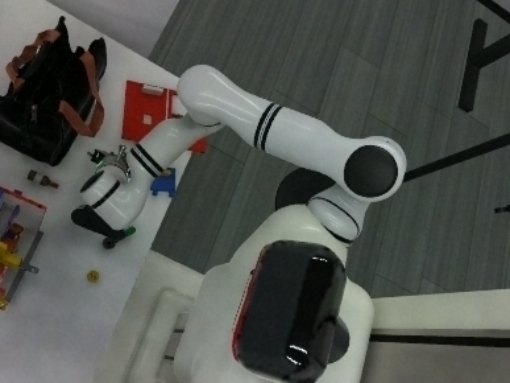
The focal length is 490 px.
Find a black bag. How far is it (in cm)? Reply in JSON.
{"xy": [59, 111], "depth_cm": 90.3}
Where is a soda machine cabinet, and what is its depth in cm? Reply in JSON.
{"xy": [5, 287], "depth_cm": 95.3}
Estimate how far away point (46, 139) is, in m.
0.947
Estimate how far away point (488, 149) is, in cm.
138.3
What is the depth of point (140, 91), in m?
1.174
